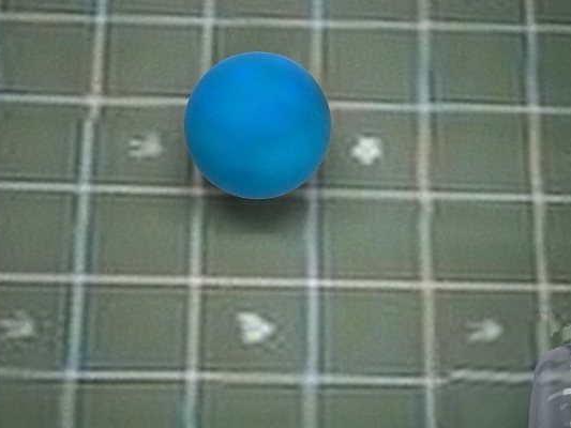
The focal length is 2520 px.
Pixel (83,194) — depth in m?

In camera coordinates, pixel (83,194) has a depth of 1.104 m.

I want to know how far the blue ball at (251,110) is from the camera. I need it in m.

The estimated depth of the blue ball at (251,110) from the camera is 1.056 m.

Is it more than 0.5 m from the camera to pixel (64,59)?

yes

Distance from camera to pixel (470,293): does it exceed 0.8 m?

yes

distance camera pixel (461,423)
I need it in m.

The distance from the camera to pixel (461,423) comes out to 1.038 m.

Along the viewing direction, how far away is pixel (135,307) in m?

Relative to the camera, pixel (135,307) sits at a depth of 1.069 m.

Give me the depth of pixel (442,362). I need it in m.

The range from the camera to pixel (442,362) is 1.055 m.

